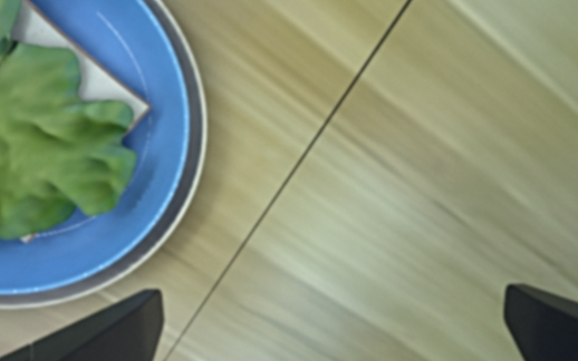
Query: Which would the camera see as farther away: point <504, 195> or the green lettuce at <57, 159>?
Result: Point <504, 195>.
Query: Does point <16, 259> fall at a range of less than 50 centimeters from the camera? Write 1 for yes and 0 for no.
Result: 1
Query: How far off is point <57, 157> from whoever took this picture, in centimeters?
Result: 23.2 centimeters.
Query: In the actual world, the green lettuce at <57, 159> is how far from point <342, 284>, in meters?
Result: 0.202 meters.
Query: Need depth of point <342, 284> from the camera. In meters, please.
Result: 0.311 meters.
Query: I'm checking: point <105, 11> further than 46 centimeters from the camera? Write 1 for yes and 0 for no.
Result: 0
